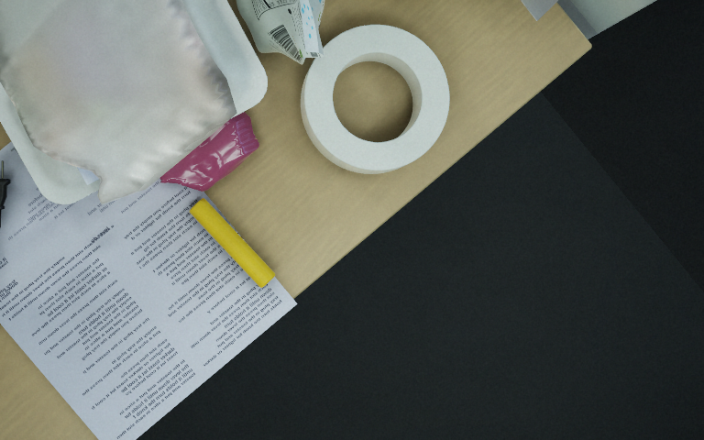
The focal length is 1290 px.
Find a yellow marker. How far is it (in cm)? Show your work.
Pixel: (209, 224)
Endpoints: (195, 203), (269, 282)
Apparent span = √((269 - 195)² + (282 - 203)²) = 108 px
Physical span ≈ 9.7 cm
Depth = focal length · physical span / apparent span = 1290 · 9.7 / 108 = 115.9 cm
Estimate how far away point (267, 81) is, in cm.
113.8
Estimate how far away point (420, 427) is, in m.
1.953
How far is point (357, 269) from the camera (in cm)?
194.9
